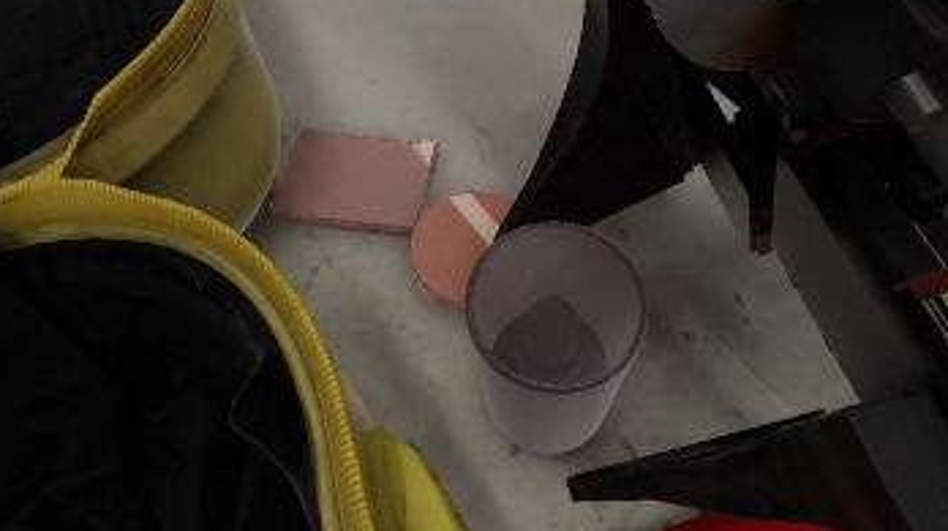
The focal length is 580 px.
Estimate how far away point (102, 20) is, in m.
0.217
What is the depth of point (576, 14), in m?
0.349
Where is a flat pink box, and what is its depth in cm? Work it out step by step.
Position in the image: (314, 181)
Edge pixels: (283, 172), (429, 190)
Size in the image = √((429 − 283)² + (190 − 172)²) = 147 px
Real size ≈ 7.6 cm
Depth = focal length × real size ÷ size in the image = 580 × 7.6 ÷ 147 = 30.0 cm
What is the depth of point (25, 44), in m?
0.211
